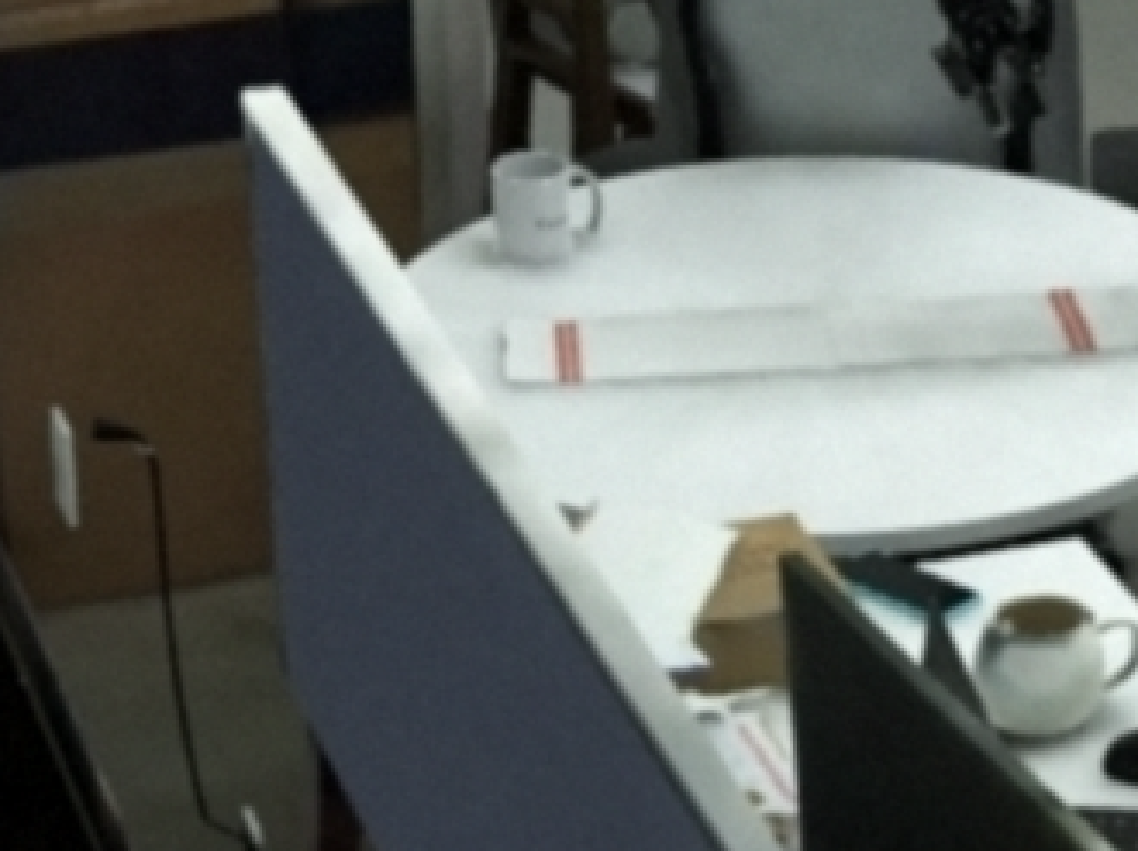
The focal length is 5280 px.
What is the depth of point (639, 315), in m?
5.353
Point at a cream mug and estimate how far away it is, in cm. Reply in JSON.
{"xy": [1019, 694], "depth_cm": 455.5}
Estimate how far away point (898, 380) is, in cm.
522.8
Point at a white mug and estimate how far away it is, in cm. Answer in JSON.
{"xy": [518, 184], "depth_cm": 543.5}
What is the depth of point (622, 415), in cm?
517.2
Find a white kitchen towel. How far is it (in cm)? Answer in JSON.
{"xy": [984, 332], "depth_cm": 531.2}
